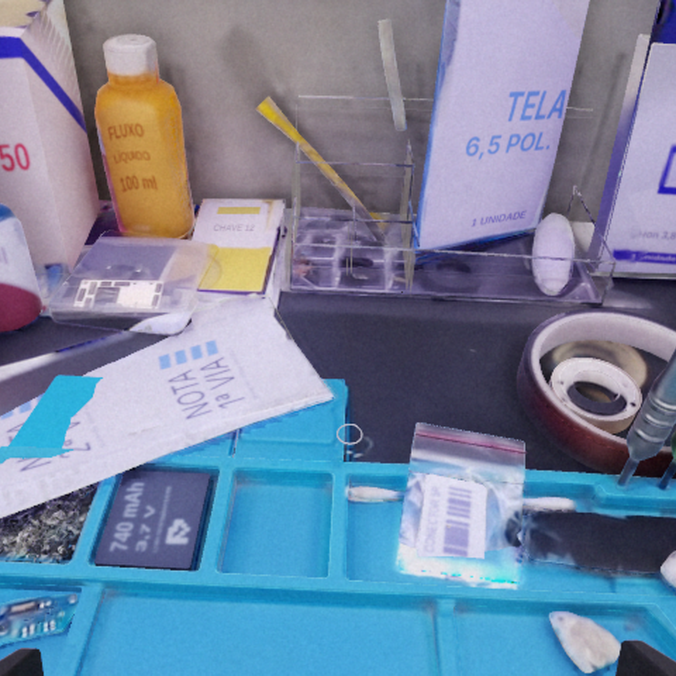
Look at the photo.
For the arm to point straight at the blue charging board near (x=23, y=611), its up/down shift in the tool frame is 60 millimeters down.
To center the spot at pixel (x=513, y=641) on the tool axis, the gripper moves 55 millimeters right and 70 millimeters down.
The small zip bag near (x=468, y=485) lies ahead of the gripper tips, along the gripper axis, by 129 millimeters.
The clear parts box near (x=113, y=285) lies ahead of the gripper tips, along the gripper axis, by 234 millimeters.
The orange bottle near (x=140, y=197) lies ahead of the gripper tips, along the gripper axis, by 267 millimeters.
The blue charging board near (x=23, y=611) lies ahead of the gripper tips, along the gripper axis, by 87 millimeters.
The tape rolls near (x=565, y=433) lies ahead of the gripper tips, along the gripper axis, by 156 millimeters.
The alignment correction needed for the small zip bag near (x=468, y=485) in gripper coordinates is 47 millimeters right and 40 millimeters down.
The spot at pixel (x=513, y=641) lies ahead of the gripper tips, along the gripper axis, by 86 millimeters.
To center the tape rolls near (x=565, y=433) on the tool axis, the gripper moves 90 millimeters right and 32 millimeters down.
